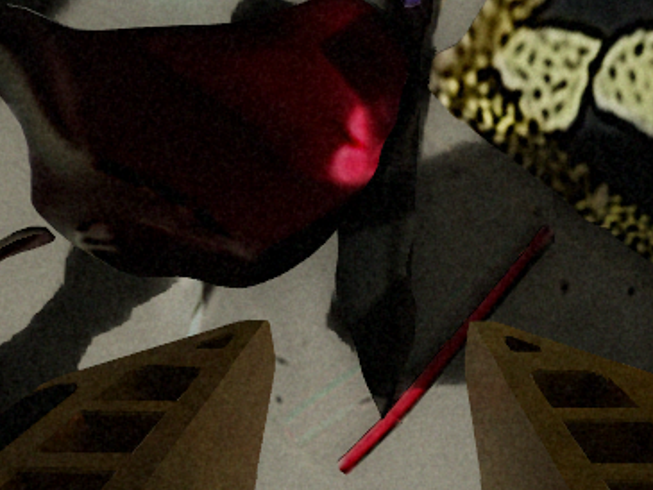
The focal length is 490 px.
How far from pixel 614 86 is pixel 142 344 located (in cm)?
14.0

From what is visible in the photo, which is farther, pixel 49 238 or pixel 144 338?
pixel 144 338

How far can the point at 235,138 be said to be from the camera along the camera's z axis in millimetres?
96

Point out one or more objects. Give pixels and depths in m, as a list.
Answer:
- shiny red cloth (290, 142): 0.104 m
- thin red strip (535, 251): 0.122 m

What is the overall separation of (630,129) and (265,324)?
9.8cm

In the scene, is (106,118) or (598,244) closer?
(106,118)

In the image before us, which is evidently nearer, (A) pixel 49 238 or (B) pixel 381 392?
(A) pixel 49 238

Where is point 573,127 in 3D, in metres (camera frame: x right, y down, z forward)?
(0.061, -0.029, 0.114)

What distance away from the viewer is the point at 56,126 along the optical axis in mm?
82

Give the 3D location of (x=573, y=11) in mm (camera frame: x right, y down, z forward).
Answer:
(58, -55, 108)

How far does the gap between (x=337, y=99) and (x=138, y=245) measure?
0.171 feet

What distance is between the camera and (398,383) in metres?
0.131

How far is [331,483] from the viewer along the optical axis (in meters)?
0.144

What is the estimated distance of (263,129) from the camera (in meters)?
0.100

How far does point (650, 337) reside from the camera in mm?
126

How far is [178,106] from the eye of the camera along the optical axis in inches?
3.54

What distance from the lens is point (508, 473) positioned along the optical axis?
69 millimetres

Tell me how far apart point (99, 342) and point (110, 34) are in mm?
88
